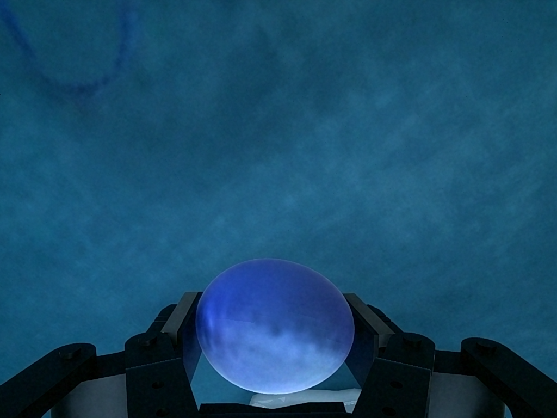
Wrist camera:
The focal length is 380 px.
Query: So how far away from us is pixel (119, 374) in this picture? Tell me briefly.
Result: The z-distance from the camera to pixel (119, 374) is 9.9 cm.
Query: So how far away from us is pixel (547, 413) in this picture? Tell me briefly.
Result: The z-distance from the camera to pixel (547, 413) is 7.7 cm.
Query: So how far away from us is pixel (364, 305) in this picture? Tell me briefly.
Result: The z-distance from the camera to pixel (364, 305) is 13.4 cm.
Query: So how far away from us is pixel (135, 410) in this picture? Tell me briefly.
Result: The z-distance from the camera to pixel (135, 410) is 7.0 cm.
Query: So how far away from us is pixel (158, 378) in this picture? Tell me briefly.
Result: The z-distance from the camera to pixel (158, 378) is 8.0 cm.
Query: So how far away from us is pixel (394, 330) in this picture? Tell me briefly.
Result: The z-distance from the camera to pixel (394, 330) is 12.3 cm.
